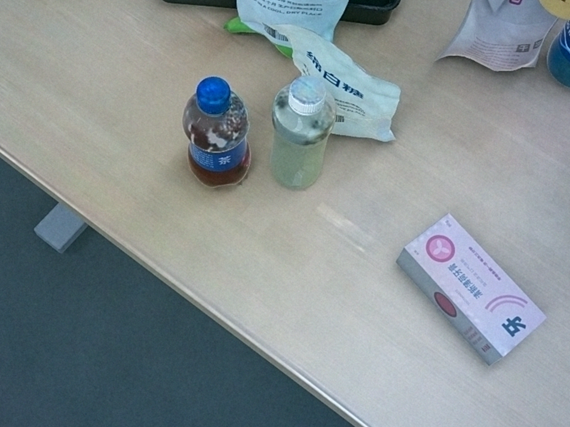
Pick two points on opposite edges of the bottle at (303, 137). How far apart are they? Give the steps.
Actual size ≈ 5.1 cm
Edge pixels: (273, 133), (326, 141)
Apparent size = sqrt((326 - 273)^2 + (141 - 133)^2) = 54 px
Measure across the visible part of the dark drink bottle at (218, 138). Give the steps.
Actual size ≈ 5.2 cm
Edge pixels: (189, 141), (245, 136)
Apparent size = sqrt((245 - 189)^2 + (141 - 136)^2) = 56 px
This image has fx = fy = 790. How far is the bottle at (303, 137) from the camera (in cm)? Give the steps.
Distance from the camera = focal length * actual size / apparent size = 790 * 5.1 / 54 = 74.6 cm
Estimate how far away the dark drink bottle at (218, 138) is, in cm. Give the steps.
Distance from the camera = focal length * actual size / apparent size = 790 * 5.2 / 56 = 73.4 cm
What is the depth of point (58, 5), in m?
0.907
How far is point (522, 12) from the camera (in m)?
0.784
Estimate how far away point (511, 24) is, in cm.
79.6
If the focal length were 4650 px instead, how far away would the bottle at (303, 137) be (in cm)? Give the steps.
Distance from the camera = focal length * actual size / apparent size = 4650 * 5.1 / 54 = 439.2 cm
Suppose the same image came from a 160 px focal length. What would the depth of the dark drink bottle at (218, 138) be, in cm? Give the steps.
Distance from the camera = focal length * actual size / apparent size = 160 * 5.2 / 56 = 14.9 cm
